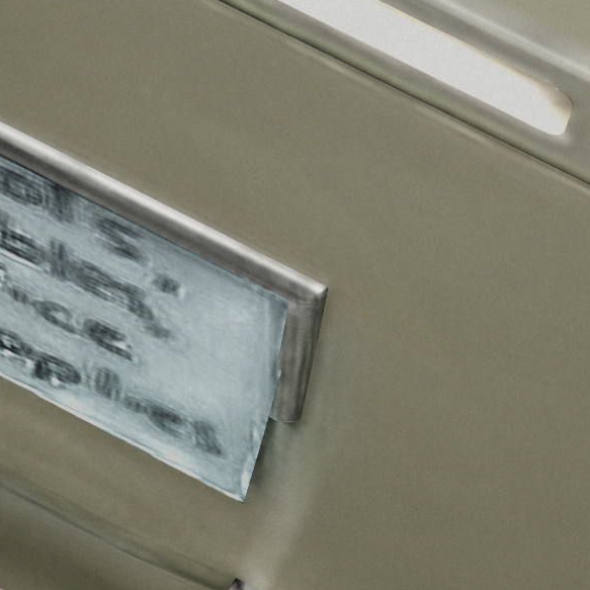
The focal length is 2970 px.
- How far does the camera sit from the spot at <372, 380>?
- 470mm
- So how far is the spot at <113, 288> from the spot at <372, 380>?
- 46mm
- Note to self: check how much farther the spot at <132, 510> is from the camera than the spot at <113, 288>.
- 93mm
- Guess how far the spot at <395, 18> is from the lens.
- 374mm
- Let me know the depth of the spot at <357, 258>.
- 437mm
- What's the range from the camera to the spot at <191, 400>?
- 501mm
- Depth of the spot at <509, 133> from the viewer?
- 384mm
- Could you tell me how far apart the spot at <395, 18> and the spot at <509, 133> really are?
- 23mm
